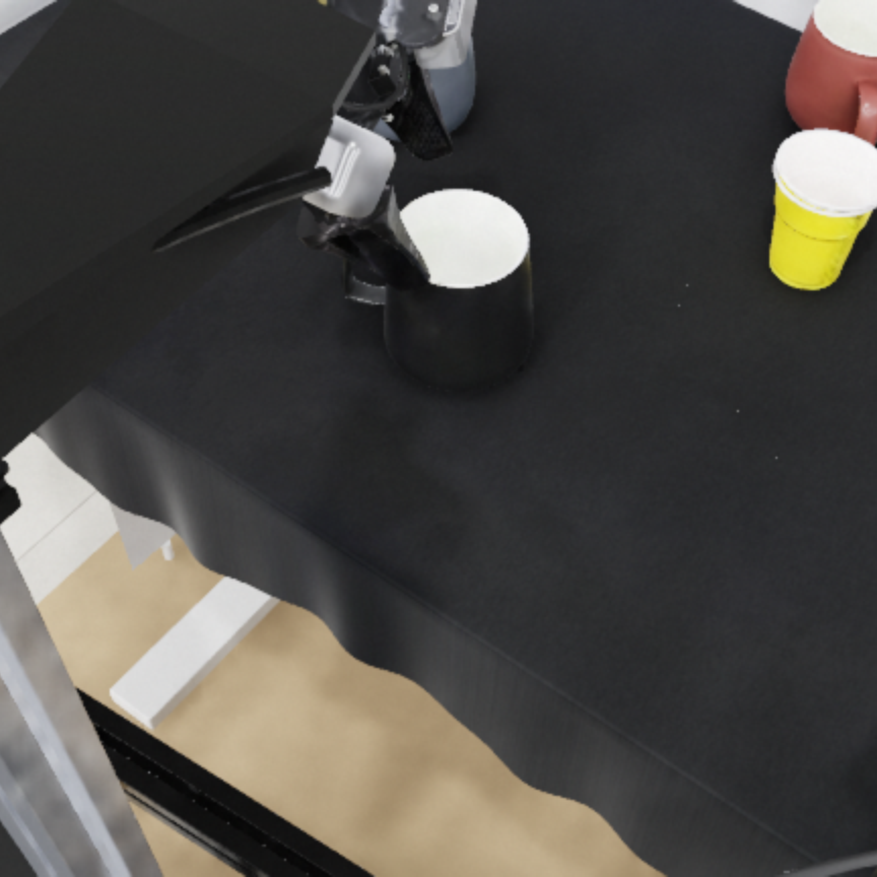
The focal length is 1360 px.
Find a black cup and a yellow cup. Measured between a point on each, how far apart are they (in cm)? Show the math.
Black cup: at (459, 252), depth ≈ 87.3 cm
Yellow cup: at (800, 264), depth ≈ 90.5 cm
Gap across the image ≈ 22.4 cm
Depth gap = 90.5 − 87.3 = 3.2 cm
Straight-line distance = √(gap across the image² + depth gap²) = √(22.4² + 3.2²) = 22.6 cm
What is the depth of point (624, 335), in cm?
88.7
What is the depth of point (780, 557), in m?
0.791
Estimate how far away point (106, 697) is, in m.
1.513
